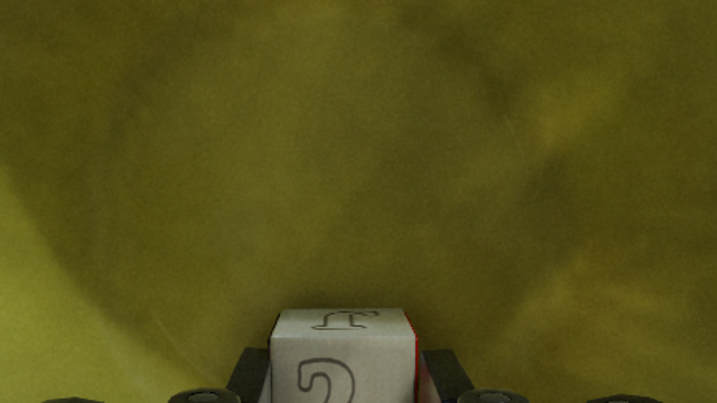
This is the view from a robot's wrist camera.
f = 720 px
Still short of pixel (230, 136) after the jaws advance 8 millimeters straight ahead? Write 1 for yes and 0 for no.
1
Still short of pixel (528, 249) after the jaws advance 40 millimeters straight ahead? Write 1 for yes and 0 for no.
0
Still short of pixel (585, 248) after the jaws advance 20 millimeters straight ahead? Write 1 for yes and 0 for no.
0
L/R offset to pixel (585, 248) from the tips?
Right: 2.2 inches
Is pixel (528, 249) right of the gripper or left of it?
Right
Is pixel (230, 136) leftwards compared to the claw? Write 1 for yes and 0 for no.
1
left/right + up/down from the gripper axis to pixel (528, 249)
Right: 1.7 inches; up: 1.2 inches
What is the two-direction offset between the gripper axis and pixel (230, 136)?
Left: 1.1 inches; up: 2.3 inches
